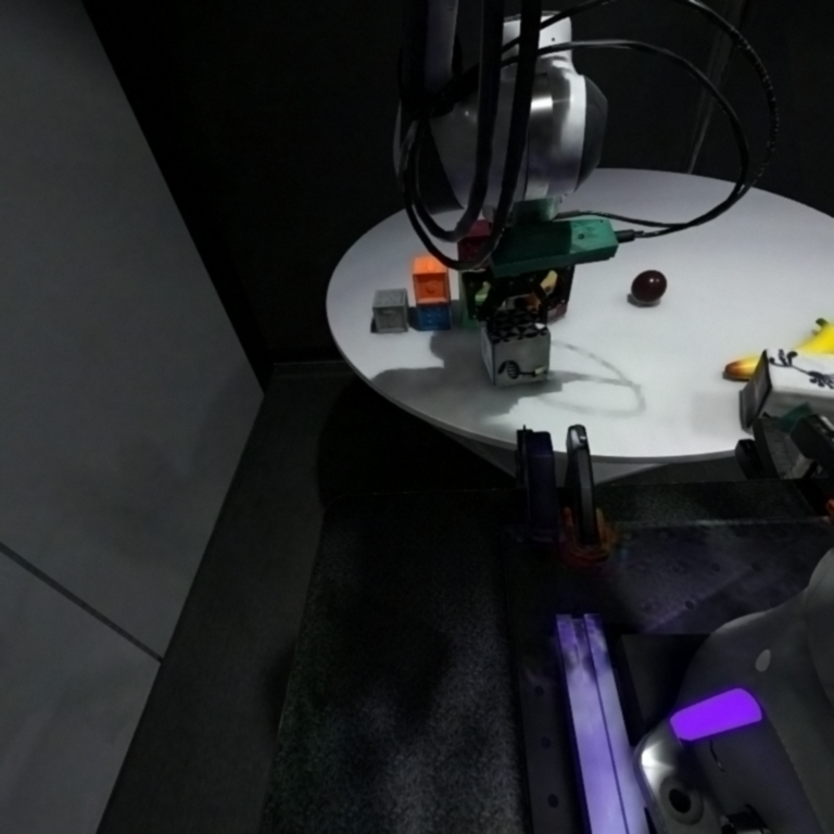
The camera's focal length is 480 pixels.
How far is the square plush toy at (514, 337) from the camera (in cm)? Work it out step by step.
Physical span: about 10.6 cm
Opposite edges: (511, 309), (521, 382)
Span in the image = sqrt((521 - 511)^2 + (382 - 309)^2) = 74 px
Distance = focal length * physical span / span in the image = 480 * 10.6 / 74 = 68.8 cm
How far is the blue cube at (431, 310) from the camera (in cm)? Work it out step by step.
Physical span: about 5.7 cm
Opposite edges: (417, 312), (451, 309)
Span in the image = sqrt((451 - 417)^2 + (312 - 309)^2) = 34 px
Distance = focal length * physical span / span in the image = 480 * 5.7 / 34 = 80.5 cm
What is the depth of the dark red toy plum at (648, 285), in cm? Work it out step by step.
Physical span: about 5.1 cm
Opposite edges: (648, 270), (648, 302)
Span in the image = 302 - 270 = 32 px
Distance = focal length * physical span / span in the image = 480 * 5.1 / 32 = 76.5 cm
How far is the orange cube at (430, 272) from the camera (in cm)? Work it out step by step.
Physical span: about 7.5 cm
Opposite edges: (429, 256), (432, 302)
Span in the image = sqrt((432 - 429)^2 + (302 - 256)^2) = 46 px
Distance = focal length * physical span / span in the image = 480 * 7.5 / 46 = 78.3 cm
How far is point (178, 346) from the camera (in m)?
1.33
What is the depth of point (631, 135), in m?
1.31
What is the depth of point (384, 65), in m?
1.23
